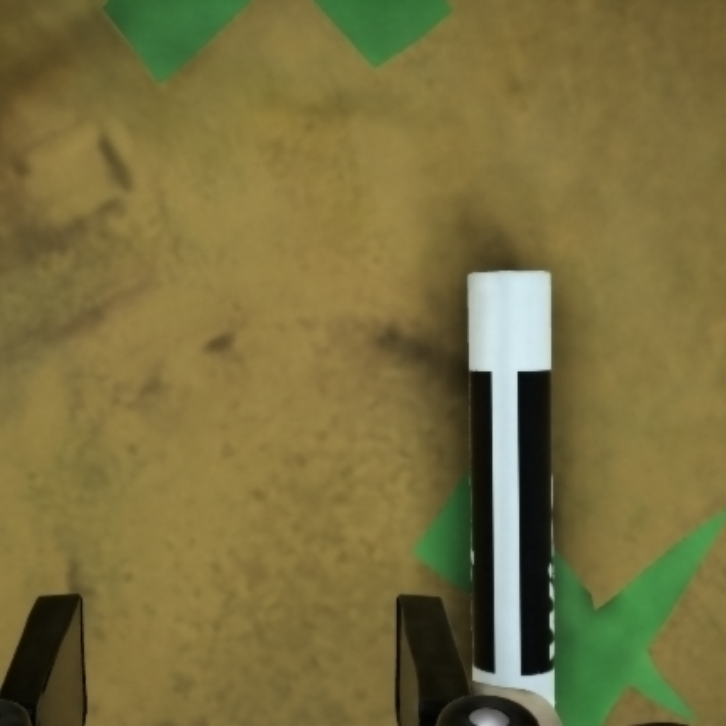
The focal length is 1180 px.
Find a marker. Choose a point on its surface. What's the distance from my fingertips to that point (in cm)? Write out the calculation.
Where the fingertips would meet: pixel (241, 639), depth: about 19.2 cm
Marker: pixel (505, 583), depth: about 24.4 cm
Ahead = object depth - fingertip depth = 24.4 - 19.2 = 5.2 cm
Right of the fingertips: about 5.3 cm
Down from the fingertips: about 0.1 cm
Straight-line distance = sqrt(ahead^2 + right^2 + down^2) = sqrt(5.2^2 + 5.3^2 + 0.1^2) = 7.4 cm
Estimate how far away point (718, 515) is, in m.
0.26
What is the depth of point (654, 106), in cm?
25.9
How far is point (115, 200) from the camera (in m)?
0.26
